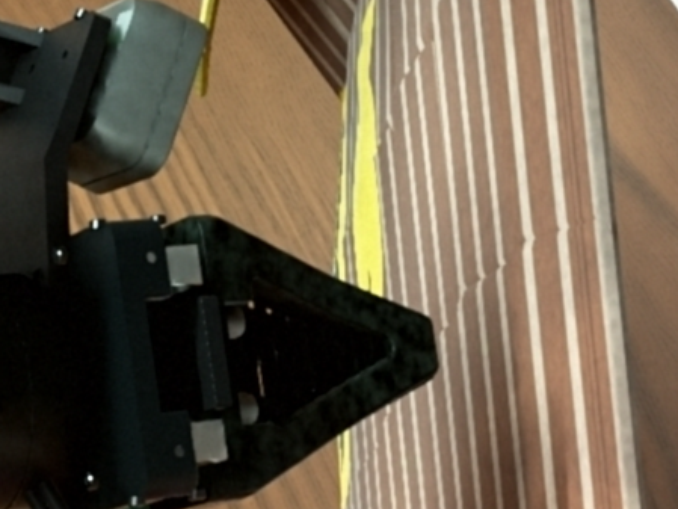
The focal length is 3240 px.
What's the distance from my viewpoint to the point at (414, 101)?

99.3 centimeters

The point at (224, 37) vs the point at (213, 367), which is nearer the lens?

The point at (213, 367)

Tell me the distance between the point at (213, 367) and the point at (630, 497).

12.5 centimeters

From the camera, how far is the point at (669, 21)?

158.9 centimeters

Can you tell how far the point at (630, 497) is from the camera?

81.1 centimeters

